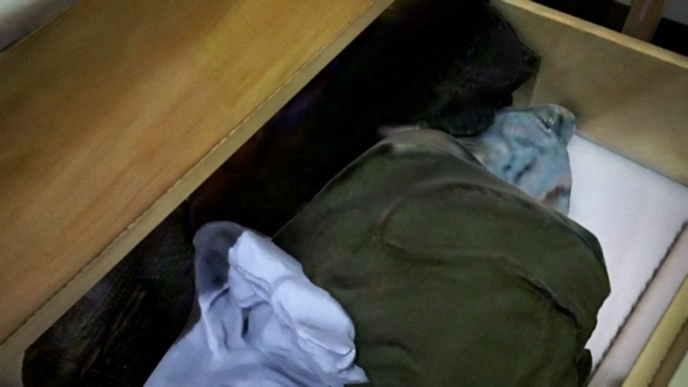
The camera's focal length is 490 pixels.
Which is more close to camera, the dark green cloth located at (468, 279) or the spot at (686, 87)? the dark green cloth located at (468, 279)
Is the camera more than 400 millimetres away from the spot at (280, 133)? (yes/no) yes
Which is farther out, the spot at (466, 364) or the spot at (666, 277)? the spot at (666, 277)
